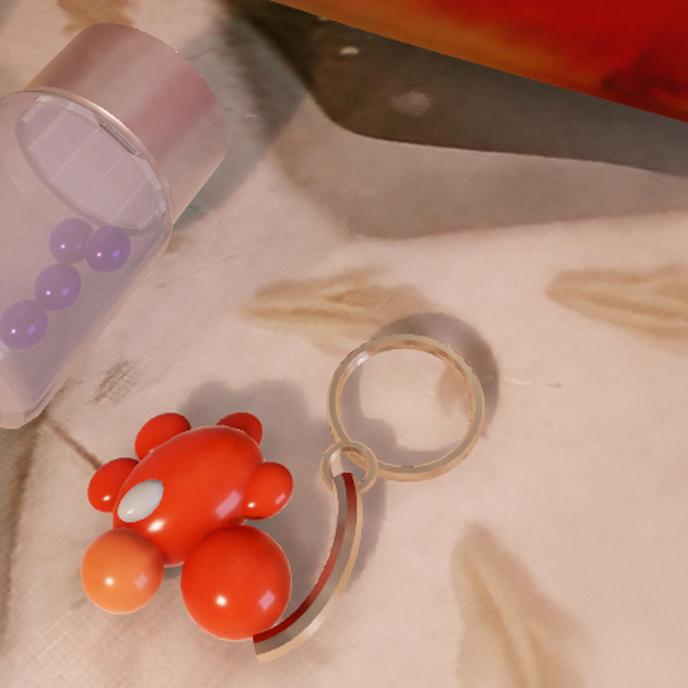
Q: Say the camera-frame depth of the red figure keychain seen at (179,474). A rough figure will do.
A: Along the camera's viewing axis, the red figure keychain seen at (179,474) is 13 centimetres out.
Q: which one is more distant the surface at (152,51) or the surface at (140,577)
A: Given the surface at (152,51) and the surface at (140,577), the farther one from the lens is the surface at (152,51).
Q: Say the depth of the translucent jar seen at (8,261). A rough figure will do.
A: By my estimate, the translucent jar seen at (8,261) is 13 centimetres from the camera.
